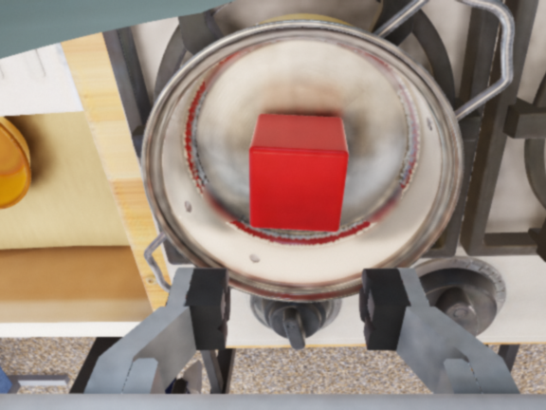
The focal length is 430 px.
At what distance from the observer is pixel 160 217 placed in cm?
14.4

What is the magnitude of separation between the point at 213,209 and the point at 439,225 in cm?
8.5

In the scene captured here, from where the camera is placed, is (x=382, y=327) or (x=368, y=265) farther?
(x=368, y=265)

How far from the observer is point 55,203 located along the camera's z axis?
0.336 m

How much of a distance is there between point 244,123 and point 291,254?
5.6cm

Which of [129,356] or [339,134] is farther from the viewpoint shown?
[339,134]

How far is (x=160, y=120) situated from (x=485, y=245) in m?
0.150

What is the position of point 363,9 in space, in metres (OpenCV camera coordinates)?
(0.032, -0.069, 0.150)

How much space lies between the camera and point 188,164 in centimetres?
16.2

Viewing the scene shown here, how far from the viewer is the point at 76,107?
7.49 inches

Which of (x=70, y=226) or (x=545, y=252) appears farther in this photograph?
(x=70, y=226)

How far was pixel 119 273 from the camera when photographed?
325 millimetres

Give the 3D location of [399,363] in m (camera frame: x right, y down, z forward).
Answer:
(0.325, 0.408, 1.096)

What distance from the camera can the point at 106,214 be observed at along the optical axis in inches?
13.25

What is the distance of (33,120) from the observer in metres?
0.299

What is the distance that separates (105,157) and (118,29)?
0.229 ft

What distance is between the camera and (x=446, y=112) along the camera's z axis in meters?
0.117
